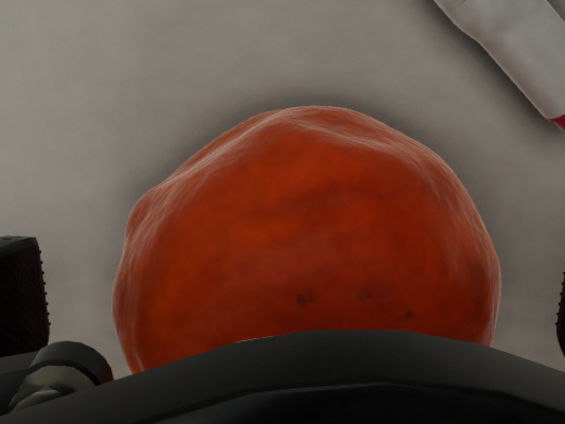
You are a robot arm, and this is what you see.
### how far between point (484, 63) and point (213, 182)
Use metres. Answer in a sentence.
The distance is about 0.068 m.

### I want to know how far point (137, 4) is from the camera. Use metres. Answer in a sentence.
I'd say 0.155 m.

### Is it point (484, 63) or point (77, 383) that's closer to the camera? Tell me briefly.
Closer: point (77, 383)

### Tell me: point (213, 182) or point (337, 83), which is nearer the camera? Tell me briefly.
point (213, 182)

